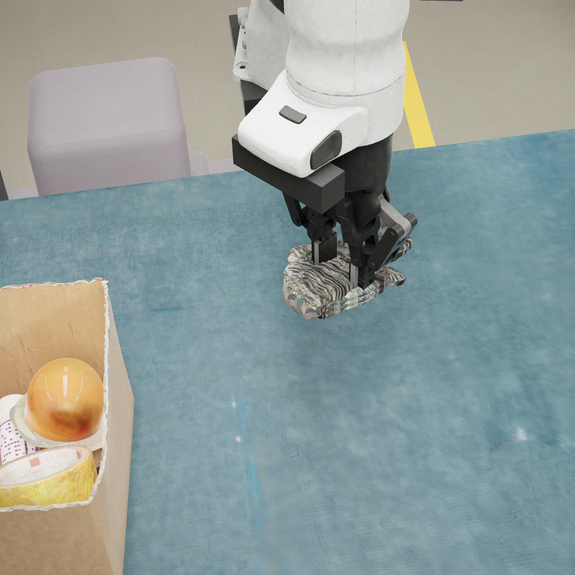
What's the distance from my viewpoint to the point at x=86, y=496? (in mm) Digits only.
897
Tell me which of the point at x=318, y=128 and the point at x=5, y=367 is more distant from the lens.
point at x=5, y=367
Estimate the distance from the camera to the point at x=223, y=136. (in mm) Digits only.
2626
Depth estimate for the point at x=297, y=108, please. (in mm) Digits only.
807
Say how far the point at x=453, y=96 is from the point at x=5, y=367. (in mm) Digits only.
1847
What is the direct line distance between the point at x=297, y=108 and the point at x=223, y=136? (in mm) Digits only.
1840
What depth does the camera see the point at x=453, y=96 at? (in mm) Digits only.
2694
